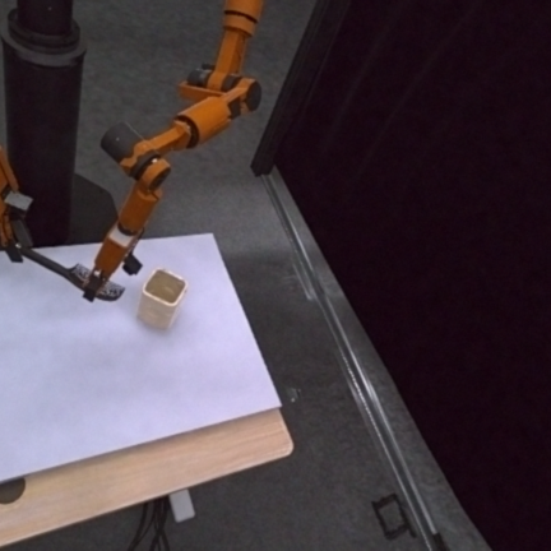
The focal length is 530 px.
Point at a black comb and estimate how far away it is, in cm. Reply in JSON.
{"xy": [24, 250], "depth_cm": 99.9}
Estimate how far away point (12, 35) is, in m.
1.031
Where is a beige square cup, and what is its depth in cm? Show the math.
Pixel: (166, 288)
Opposite edges: (148, 324), (173, 273)
Span in the image = √((173 − 148)² + (324 − 273)²) = 57 px
Real span ≈ 12.5 cm
Distance from the camera = focal length × real span ÷ span in the image = 530 × 12.5 ÷ 57 = 116.2 cm
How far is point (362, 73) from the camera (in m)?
1.959
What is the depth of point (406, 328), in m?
1.895
